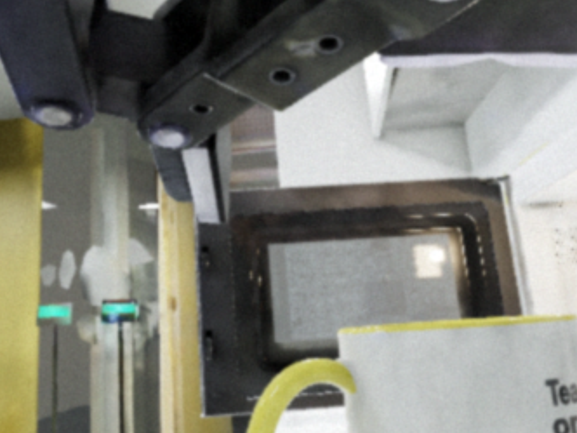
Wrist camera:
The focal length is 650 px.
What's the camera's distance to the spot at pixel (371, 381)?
It's roughly 21.5cm from the lens.
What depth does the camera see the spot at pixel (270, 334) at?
Somewhere near 74.0cm.
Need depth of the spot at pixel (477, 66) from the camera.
The depth is 154.5cm.
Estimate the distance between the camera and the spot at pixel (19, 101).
Its depth is about 10.1cm.
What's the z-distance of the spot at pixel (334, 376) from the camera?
It's roughly 22.0cm from the lens.
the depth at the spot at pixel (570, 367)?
Approximately 20.7cm.
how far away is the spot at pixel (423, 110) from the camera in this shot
Approximately 185.0cm.
